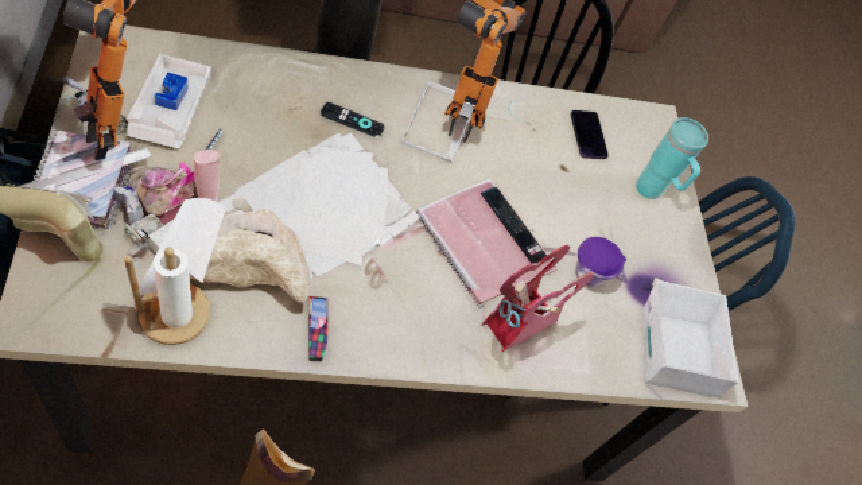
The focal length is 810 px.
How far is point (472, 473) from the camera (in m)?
2.412
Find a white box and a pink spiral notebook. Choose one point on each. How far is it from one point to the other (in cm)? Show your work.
White box: pixel (178, 121), depth ≈ 191.2 cm
Pink spiral notebook: pixel (463, 214), depth ≈ 193.3 cm
Gap across the image ≈ 71.0 cm
Depth gap = 193.3 − 191.2 = 2.1 cm
Total distance = √(gap across the image² + depth gap²) = √(71.0² + 2.1²) = 71.0 cm
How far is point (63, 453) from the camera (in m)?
2.203
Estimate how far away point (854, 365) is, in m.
2.917
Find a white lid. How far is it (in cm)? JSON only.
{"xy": [455, 146], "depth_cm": 205.3}
